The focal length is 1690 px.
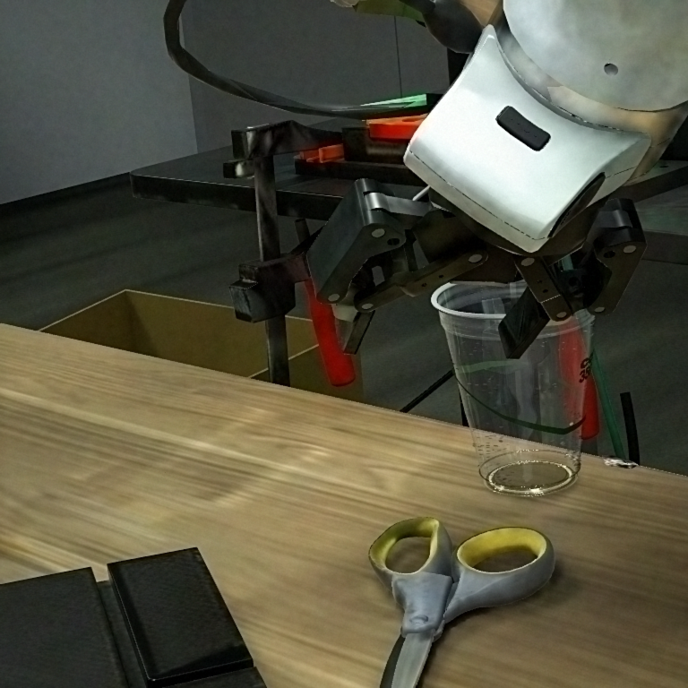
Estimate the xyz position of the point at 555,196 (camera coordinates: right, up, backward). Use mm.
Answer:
(80, 56, -636)

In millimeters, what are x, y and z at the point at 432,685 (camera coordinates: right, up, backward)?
(39, -150, -739)

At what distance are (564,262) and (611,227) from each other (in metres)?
0.235

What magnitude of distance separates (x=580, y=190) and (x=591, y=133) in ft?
0.083

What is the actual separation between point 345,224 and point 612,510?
0.855 ft

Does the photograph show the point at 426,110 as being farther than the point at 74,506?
No

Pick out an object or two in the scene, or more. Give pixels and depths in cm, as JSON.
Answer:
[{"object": "scissors", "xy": [425, 618], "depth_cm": 77.8}]

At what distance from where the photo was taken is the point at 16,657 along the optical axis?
0.750m

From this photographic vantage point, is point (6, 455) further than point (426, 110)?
Yes

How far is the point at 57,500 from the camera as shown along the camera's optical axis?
100.2 centimetres

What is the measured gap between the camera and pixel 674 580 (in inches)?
32.19

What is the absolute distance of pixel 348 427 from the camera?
107.6 centimetres

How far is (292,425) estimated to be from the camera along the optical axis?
3.582ft

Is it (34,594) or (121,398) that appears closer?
(34,594)

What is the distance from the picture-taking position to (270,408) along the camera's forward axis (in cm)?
112.8

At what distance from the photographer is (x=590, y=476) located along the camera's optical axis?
0.957 m

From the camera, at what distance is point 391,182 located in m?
1.171

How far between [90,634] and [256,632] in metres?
0.084
